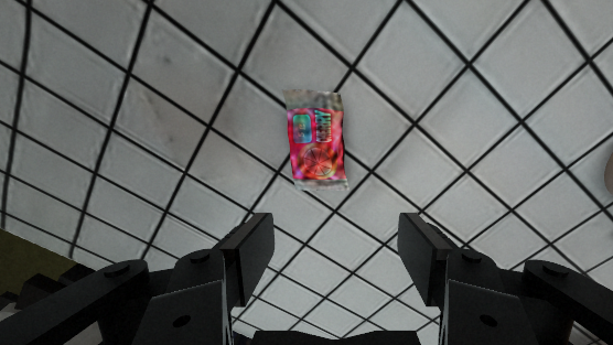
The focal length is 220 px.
The approach-axis offset between the TCP and the pinkish red wrapped candy is 32 millimeters.
Pointing the fingers straight at the pinkish red wrapped candy calls for a shift of 9 millimeters left and 32 millimeters up.
Relative to where the jaws point in the wrist view, point (x=288, y=197) is 3 millimeters up.
To center on point (x=499, y=237), the arm must translate right.
The left-right offset of point (x=288, y=197) with respect to the end effector is 33 millimeters left.
The camera is separated from point (x=499, y=237) by 165 millimeters.
Point (x=288, y=197) is at a depth of 155 millimeters.
Seen from the hand camera, aiming at point (x=499, y=237) calls for a shift down.
